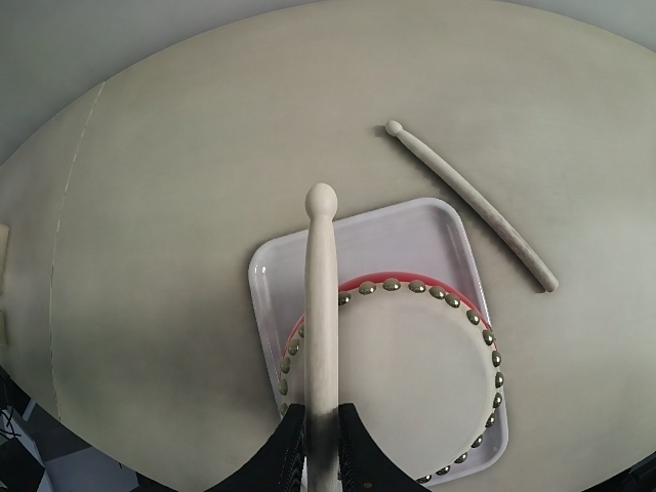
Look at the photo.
### If you measured from the camera, how much farther would pixel (193, 335) be than pixel (477, 318)?
[A] 3.4 inches
[B] 8.9 inches
[C] 5.5 inches
[D] 14.3 inches
C

### If you measured from the camera, how much farther would pixel (540, 353) be than the wooden drumstick @ (319, 269)?
[A] 3.3 inches
[B] 1.6 inches
A

### If you measured from the camera, how much farther would pixel (131, 88) be than pixel (196, 336)?
[A] 4.8 inches
[B] 10.1 inches
[C] 21.1 inches
[D] 44.2 inches
A

